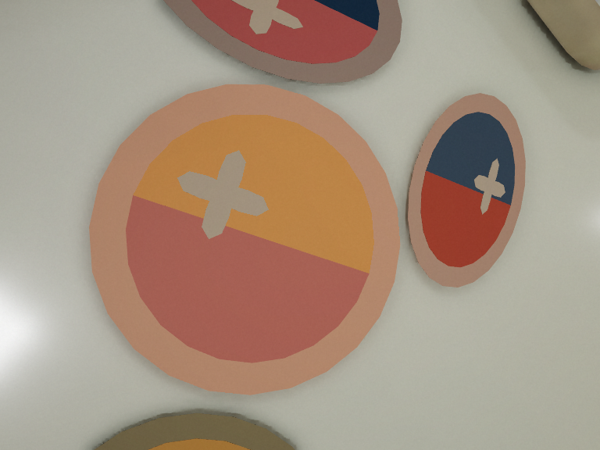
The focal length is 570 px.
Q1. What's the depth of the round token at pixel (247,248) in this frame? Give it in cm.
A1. roughly 12.6 cm

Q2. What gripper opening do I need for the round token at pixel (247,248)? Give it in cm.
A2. roughly 6.9 cm

